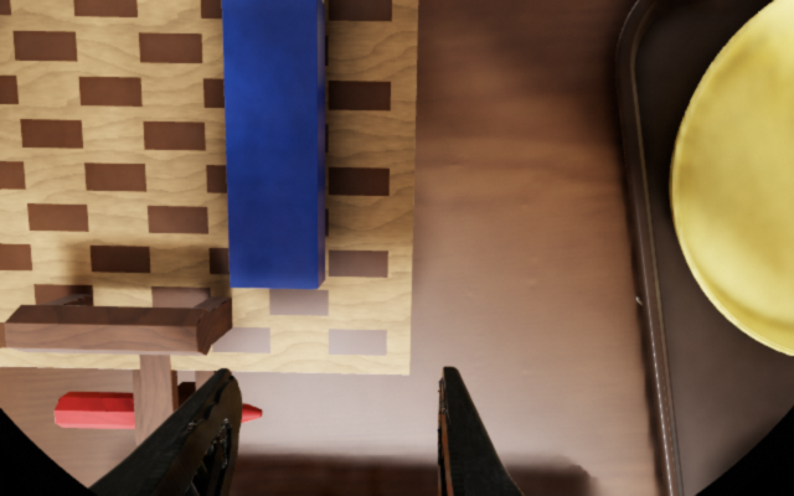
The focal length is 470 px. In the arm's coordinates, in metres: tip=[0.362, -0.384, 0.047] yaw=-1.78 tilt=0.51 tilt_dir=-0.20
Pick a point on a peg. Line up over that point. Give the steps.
Peg: pixel (72, 412)
Spot straight below the gripper: (358, 317)
Offset right in the picture ≈ -0.123 m
Offset up in the picture ≈ -0.046 m
Picture right, in the arm's axes = (cos(yaw), sin(yaw)) = (cos(-1.78), sin(-1.78)) = (-0.208, -0.978)
Picture up, in the arm's axes = (-sin(yaw), cos(yaw)) = (0.978, -0.208)
Move = offset right × picture right + offset up × picture up = -0.123 × (-0.208, -0.978) + (-0.046) × (0.978, -0.208) = (-0.019, 0.130) m
Goal = tip + move = (0.362, -0.384) + (-0.019, 0.130) = (0.343, -0.254) m
Distance to move = √((-0.019)² + 0.130²) = 0.131 m
Lined up before moving (within 0.02 m)? 0.131 ≥ 0.02, so no
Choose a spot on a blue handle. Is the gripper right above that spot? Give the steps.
Blue handle: pixel (294, 42)
Spot straight below the gripper: (358, 317)
Offset right in the picture ≈ -0.017 m
Offset up in the picture ≈ 0.095 m
Picture right, in the arm's axes = (cos(yaw), sin(yaw)) = (cos(-1.78), sin(-1.78)) = (-0.208, -0.978)
Picture up, in the arm's axes = (-sin(yaw), cos(yaw)) = (0.978, -0.208)
Move = offset right × picture right + offset up × picture up = -0.017 × (-0.208, -0.978) + 0.095 × (0.978, -0.208) = (0.096, -0.003) m
Goal = tip + move = (0.362, -0.384) + (0.096, -0.003) = (0.458, -0.387) m
Distance to move = √(0.096² + (-0.003)²) = 0.096 m
Lined up (within 0.02 m)? 0.096 ≥ 0.02, so no
